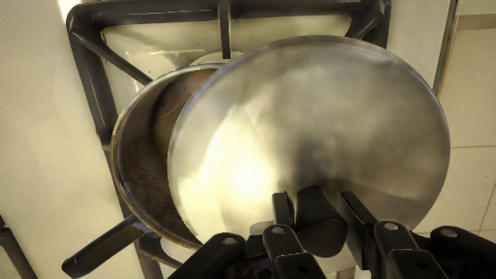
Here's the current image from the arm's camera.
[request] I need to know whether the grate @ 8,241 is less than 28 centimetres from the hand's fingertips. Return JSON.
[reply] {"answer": false}
